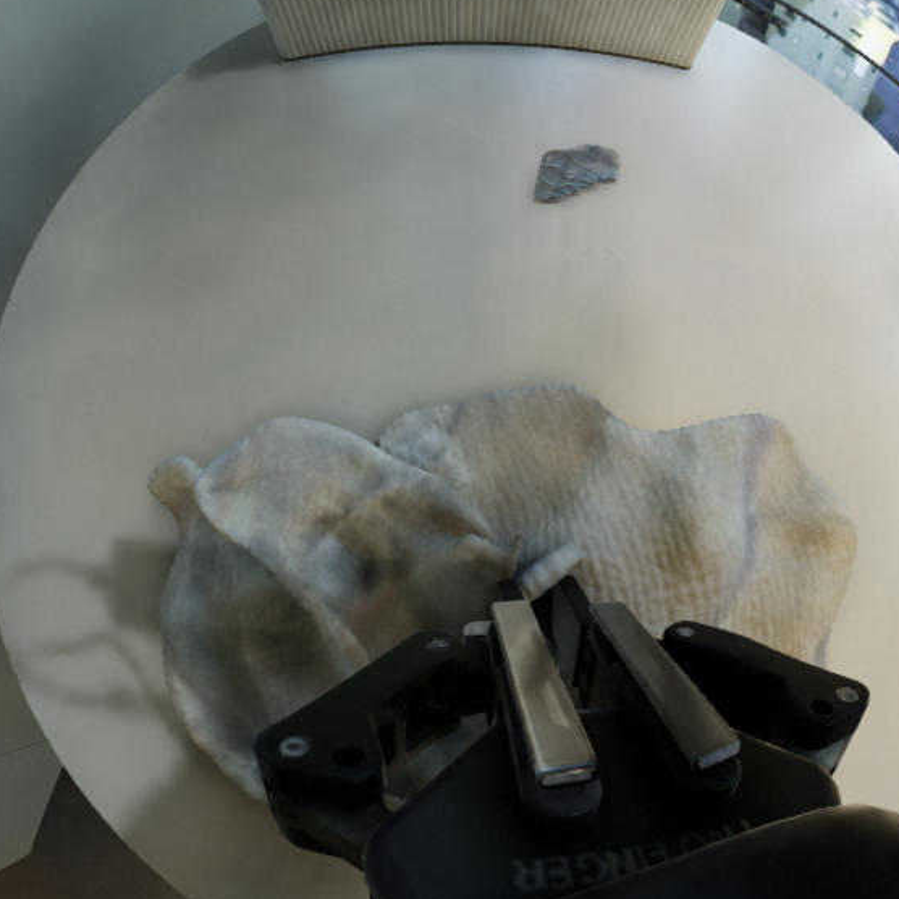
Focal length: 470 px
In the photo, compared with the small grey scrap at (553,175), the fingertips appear lower.
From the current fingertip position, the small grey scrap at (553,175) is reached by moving 3.0 centimetres to the right, 20.2 centimetres up and 11.1 centimetres forward.
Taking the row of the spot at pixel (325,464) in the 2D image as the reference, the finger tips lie below it.
